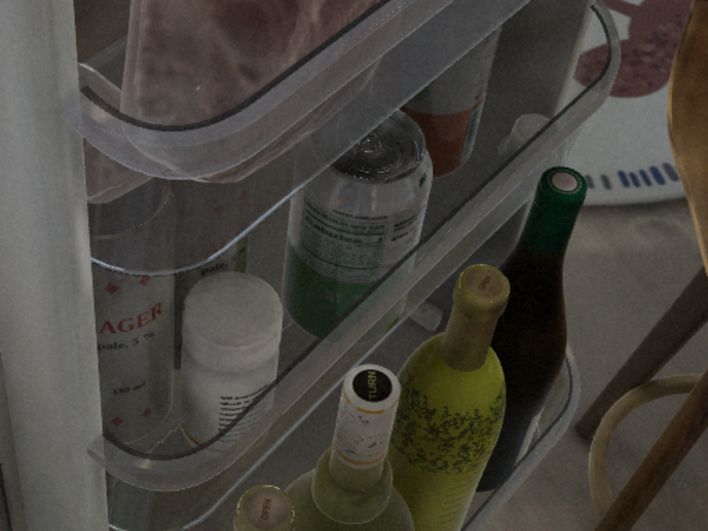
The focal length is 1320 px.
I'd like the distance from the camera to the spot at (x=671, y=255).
2010 millimetres.
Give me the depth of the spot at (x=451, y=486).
811 millimetres.
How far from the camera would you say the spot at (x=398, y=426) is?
790 millimetres.
